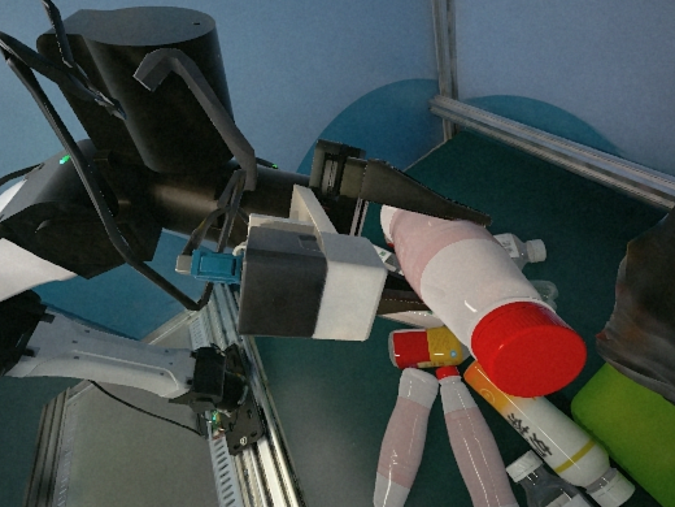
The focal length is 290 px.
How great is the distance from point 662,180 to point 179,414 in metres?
0.910

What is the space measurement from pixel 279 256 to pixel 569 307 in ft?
1.750

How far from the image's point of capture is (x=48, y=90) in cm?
42.8

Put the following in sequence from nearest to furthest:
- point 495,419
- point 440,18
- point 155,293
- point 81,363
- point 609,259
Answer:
point 81,363
point 495,419
point 609,259
point 440,18
point 155,293

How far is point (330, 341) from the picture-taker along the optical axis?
56.6 cm

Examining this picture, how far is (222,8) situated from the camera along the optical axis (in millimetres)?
471

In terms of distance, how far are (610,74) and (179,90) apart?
0.587 metres

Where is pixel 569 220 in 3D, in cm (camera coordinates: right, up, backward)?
(40.8, 5.5, -54.2)

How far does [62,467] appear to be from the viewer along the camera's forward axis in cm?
61.3

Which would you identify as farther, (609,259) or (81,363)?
(609,259)

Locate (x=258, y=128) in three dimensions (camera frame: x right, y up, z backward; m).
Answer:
(-0.160, 0.248, -0.599)

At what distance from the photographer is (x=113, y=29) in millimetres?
127

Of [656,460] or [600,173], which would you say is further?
[600,173]

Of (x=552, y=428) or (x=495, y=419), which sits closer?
(x=552, y=428)

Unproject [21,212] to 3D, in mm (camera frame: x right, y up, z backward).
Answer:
(-177, 22, -159)

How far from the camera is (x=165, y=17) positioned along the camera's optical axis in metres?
0.142

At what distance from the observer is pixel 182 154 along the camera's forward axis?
0.152 m

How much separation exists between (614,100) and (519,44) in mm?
183

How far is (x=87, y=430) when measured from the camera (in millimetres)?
646

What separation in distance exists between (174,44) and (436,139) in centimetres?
82.3

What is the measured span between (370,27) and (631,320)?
0.639 meters

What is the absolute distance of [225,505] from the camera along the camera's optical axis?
45.9 centimetres

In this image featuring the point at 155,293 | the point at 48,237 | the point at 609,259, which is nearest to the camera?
the point at 48,237
